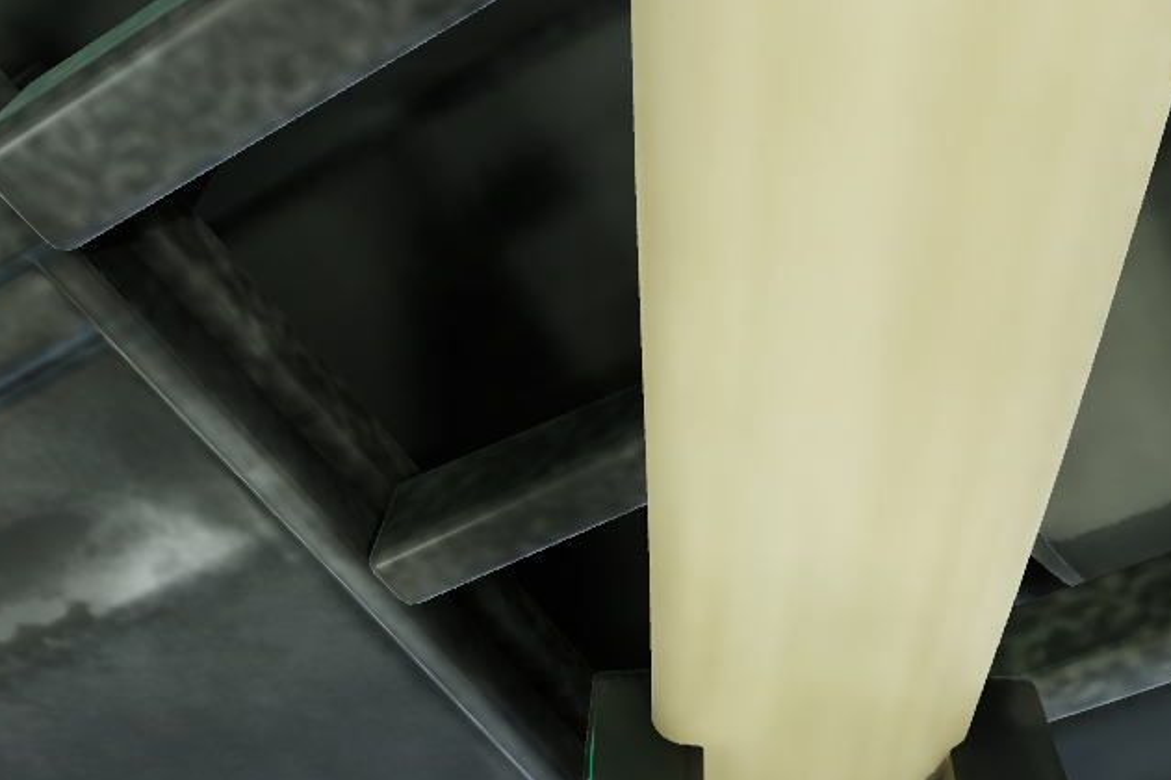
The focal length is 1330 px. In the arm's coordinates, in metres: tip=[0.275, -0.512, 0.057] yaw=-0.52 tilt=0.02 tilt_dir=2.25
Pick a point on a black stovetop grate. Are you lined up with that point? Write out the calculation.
Black stovetop grate: at (193, 82)
Where the gripper would land: (733, 115)
Error right in the image ≈ -0.054 m
Error up in the image ≈ 0.028 m
Image right, in the arm's axes = (cos(yaw), sin(yaw)) = (cos(-0.52), sin(-0.52)) = (0.868, -0.497)
Image up, in the arm's axes = (-sin(yaw), cos(yaw)) = (0.497, 0.868)
Move = error right × image right + error up × image up = -0.054 × (0.868, -0.497) + 0.028 × (0.497, 0.868) = (-0.033, 0.051) m
Target = tip + move = (0.275, -0.512) + (-0.033, 0.051) = (0.242, -0.461) m
Length of the move = √((-0.033)² + 0.051²) = 0.061 m
Lined up (within 0.02 m)? 0.061 ≥ 0.02, so no
